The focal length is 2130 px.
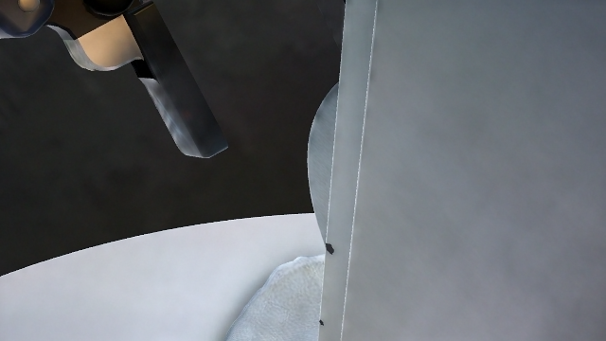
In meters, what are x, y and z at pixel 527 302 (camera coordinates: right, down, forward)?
(0.037, 0.022, 0.354)

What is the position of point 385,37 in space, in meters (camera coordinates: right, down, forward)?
(0.012, -0.020, 0.317)

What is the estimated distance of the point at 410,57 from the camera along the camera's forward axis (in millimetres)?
315

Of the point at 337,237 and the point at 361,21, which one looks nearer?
the point at 361,21

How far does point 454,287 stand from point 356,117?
3.6cm

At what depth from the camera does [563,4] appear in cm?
26.7

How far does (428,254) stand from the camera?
1.223 feet

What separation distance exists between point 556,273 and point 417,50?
0.047m

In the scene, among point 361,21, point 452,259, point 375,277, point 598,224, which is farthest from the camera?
point 375,277

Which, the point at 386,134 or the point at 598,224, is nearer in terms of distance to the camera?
the point at 598,224

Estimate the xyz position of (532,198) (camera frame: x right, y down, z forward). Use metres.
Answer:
(0.034, 0.004, 0.320)

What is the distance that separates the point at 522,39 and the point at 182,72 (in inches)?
7.94

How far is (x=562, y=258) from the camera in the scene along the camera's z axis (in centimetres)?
32.8

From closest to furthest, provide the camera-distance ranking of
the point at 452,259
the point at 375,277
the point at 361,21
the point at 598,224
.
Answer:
the point at 598,224 < the point at 361,21 < the point at 452,259 < the point at 375,277

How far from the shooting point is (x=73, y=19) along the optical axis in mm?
472

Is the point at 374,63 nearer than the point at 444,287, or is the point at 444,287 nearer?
the point at 374,63

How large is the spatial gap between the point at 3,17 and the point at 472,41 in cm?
18.9

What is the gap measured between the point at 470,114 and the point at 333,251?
11.8 centimetres

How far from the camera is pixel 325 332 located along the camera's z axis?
18.72 inches

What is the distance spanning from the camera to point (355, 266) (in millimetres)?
409

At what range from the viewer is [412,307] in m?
0.401

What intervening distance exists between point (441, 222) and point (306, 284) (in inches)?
29.36

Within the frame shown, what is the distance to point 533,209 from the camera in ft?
1.060
